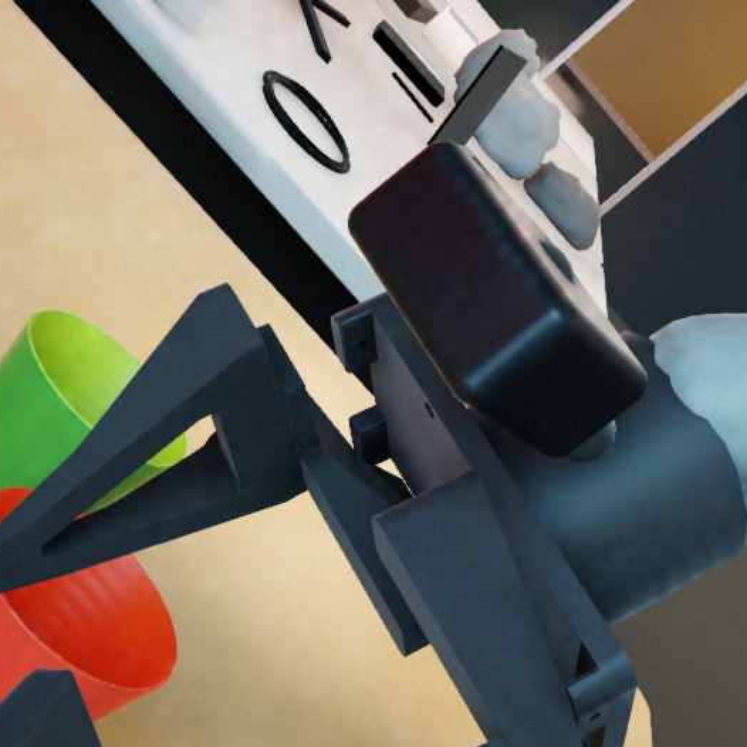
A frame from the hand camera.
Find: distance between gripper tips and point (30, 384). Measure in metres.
It's 0.441 metres.
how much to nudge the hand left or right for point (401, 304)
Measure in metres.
Best guess: 0.025 metres to the left.
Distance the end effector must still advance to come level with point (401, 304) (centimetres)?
Around 10.4 centimetres forward.
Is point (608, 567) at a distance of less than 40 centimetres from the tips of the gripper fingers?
yes
